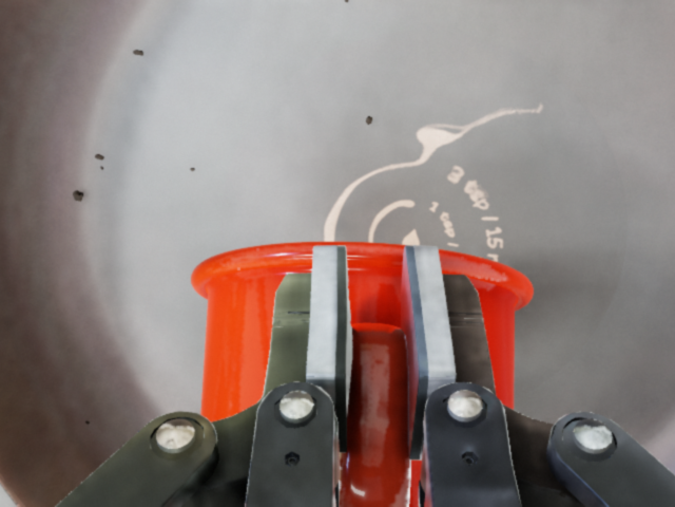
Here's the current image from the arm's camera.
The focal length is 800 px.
Q: Of pixel (591, 499) and pixel (19, 418), which one is farther from the camera?
A: Pixel (19, 418).
Q: When you look at this photo, can you tell me which of the two, pixel (196, 48) or pixel (413, 301), is positioned farther away from the camera that took it?
A: Pixel (196, 48).
Q: How far is pixel (413, 301) from pixel (495, 435)? Don't use digits.
A: Three centimetres.
Q: Need depth of pixel (207, 278) from the camera. Don't use digits.
A: Twenty centimetres.
Q: Is it the case that pixel (495, 435) is closer to the camera than pixel (24, 298)? Reply YES or NO.
A: YES.
Q: how far pixel (591, 499) from pixel (196, 48)
Don't use digits.
A: Twenty centimetres.
Q: Estimate, in the real 3D scene, the distance from pixel (207, 278) to pixel (19, 418). Don't use digits.
A: Twelve centimetres.
